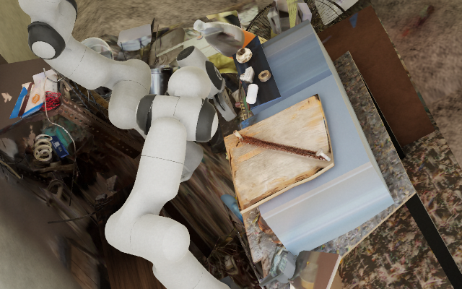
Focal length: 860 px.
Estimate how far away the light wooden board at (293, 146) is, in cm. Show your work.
Real size ~ 29.0 cm
Opposite edges: (231, 175), (329, 131)
Size in pixels = sqrt((329 - 231)**2 + (175 - 131)**2) = 107 px
Distance = focal length * real size / size in pixels = 860 * 29.0 / 107 = 233.1 cm
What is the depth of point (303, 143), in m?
2.283
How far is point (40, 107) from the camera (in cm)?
284.2
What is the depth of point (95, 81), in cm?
255.9
